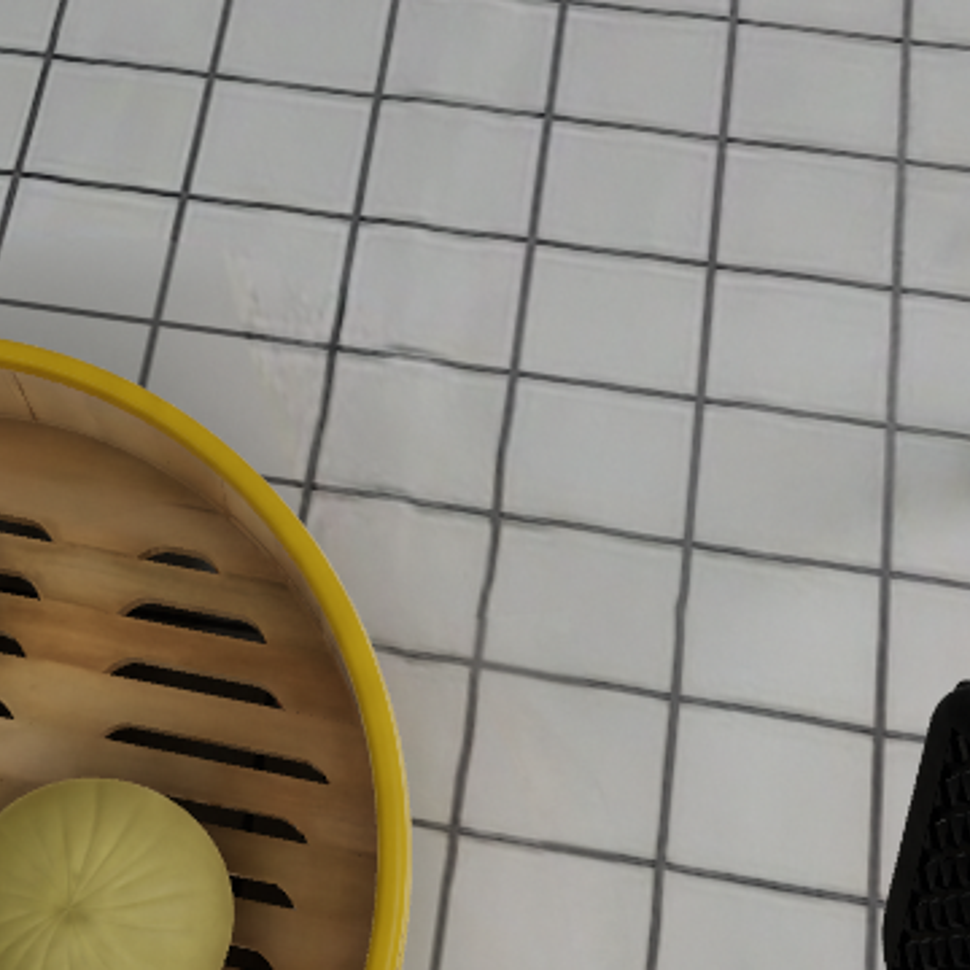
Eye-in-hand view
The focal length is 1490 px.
Q: In the left-right direction, how far is the point at 338,359 from the fingers?
A: Should be 1.6 centimetres right.
Q: Relative to the gripper, how far over to the left or right is the point at 367,497?
A: My estimate is 2.2 centimetres right.
Q: How far ahead of your fingertips is the point at 338,359, counting only the way the gripper faces?
A: Approximately 28.6 centimetres.
Q: how far till the fingertips are even with the point at 704,454
A: 26.3 centimetres.
Q: how far do I still have to push forward to be even with the point at 367,497
A: Looks like 25.8 centimetres.
Q: side-to-side offset of the point at 704,454 from fingertips
A: 10.7 centimetres right, more or less.
